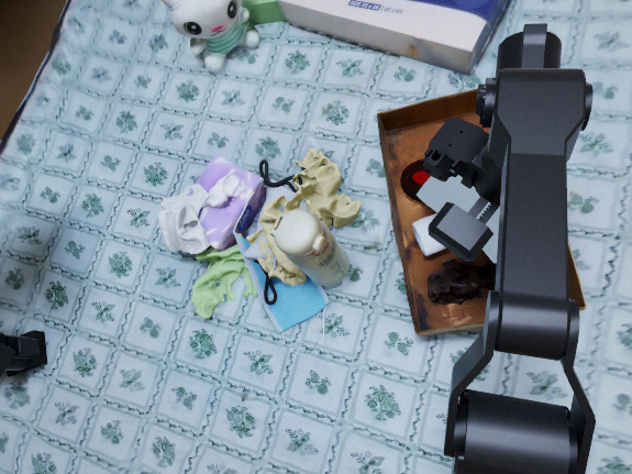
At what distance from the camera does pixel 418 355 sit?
2.226ft

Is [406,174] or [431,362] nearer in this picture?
[431,362]

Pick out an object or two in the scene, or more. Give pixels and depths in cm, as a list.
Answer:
- dark crumpled cloth (461,279): 64.5 cm
- purple tissue pack (220,219): 74.9 cm
- white plush rabbit (204,14): 79.3 cm
- yellow towel (313,176): 75.3 cm
- green cloth (209,297): 77.9 cm
- white crumpled cloth (173,226): 74.0 cm

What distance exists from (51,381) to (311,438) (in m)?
0.47

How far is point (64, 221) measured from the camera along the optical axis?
2.955 ft

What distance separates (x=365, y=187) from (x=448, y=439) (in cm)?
51.2

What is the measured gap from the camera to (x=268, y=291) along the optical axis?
764mm

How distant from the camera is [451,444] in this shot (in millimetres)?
306

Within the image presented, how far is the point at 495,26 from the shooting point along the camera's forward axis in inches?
31.12

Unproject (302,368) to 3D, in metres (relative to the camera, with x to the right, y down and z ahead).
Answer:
(-0.020, 0.199, 0.716)

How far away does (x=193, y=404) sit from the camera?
743mm

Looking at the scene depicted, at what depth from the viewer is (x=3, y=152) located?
3.167 feet

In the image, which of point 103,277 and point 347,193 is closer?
point 347,193

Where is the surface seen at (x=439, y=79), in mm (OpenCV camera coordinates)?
(203, -258, 789)

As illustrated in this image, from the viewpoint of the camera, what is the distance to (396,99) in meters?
0.80

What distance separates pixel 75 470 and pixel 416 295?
0.61 meters

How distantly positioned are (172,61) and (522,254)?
844 millimetres

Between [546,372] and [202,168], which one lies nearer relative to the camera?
[546,372]
